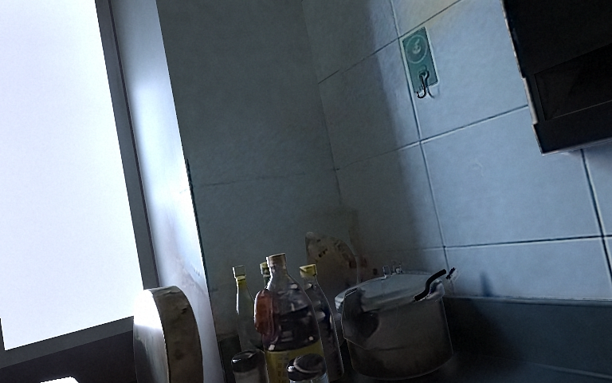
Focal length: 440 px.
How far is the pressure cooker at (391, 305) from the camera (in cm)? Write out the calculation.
Physical size ≈ 24.1 cm
Opposite edges: (388, 265), (398, 379)
Size in pixels = √((398 - 388)² + (379 - 265)²) = 114 px
Distance from the camera = focal length · physical size / size in pixels = 440 · 24.1 / 114 = 93.0 cm
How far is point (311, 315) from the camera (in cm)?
85.6
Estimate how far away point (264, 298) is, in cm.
84.8
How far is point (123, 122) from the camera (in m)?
1.375
